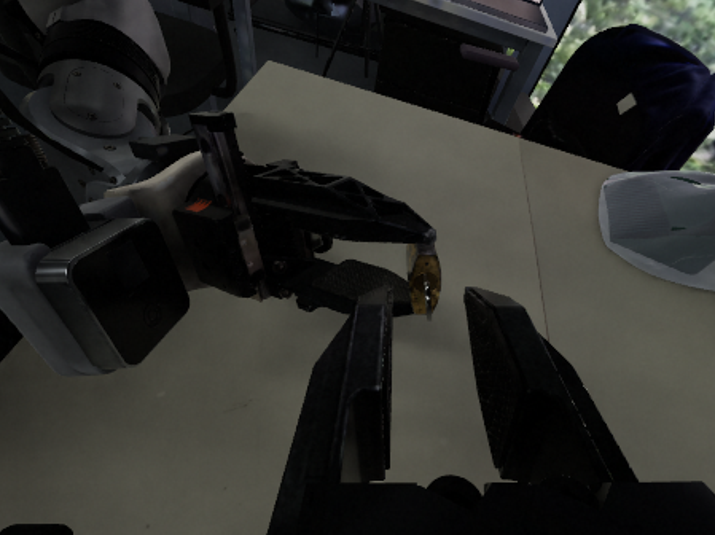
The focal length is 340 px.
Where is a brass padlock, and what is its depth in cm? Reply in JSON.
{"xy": [421, 265], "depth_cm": 11.3}
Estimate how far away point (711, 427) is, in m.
0.32
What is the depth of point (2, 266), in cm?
9.3
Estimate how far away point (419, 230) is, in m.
0.12
